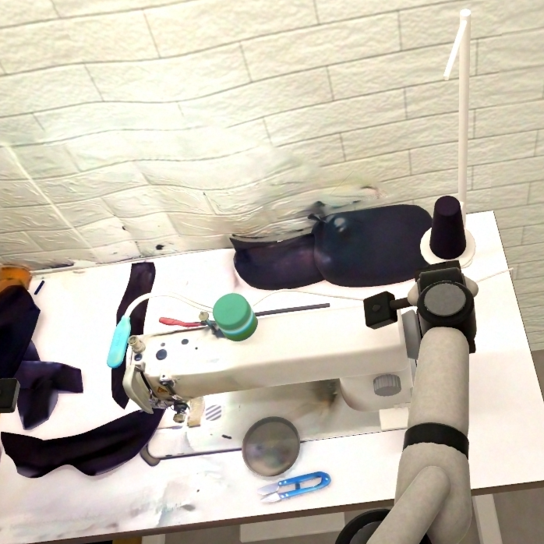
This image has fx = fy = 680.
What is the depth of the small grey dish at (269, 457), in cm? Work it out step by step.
Physical span ~ 9.8 cm
Opposite edges: (270, 416), (270, 476)
Apparent span = 476 - 416 = 60 px
Depth = focal length * physical span / apparent span = 680 * 9.8 / 60 = 111.1 cm
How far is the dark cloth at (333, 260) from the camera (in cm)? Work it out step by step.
Physical span ~ 13.6 cm
Opposite edges: (329, 214), (336, 285)
Apparent span = sqrt((336 - 329)**2 + (285 - 214)**2) = 71 px
Depth = focal length * physical span / apparent span = 680 * 13.6 / 71 = 130.3 cm
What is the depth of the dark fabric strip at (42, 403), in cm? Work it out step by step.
Physical span ~ 6.9 cm
Opposite edges: (18, 411), (57, 399)
Apparent span = sqrt((57 - 18)**2 + (411 - 399)**2) = 41 px
Depth = focal length * physical span / apparent span = 680 * 6.9 / 41 = 114.4 cm
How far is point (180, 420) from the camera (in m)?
1.064
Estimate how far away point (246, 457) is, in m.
1.137
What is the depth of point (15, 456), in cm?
118.8
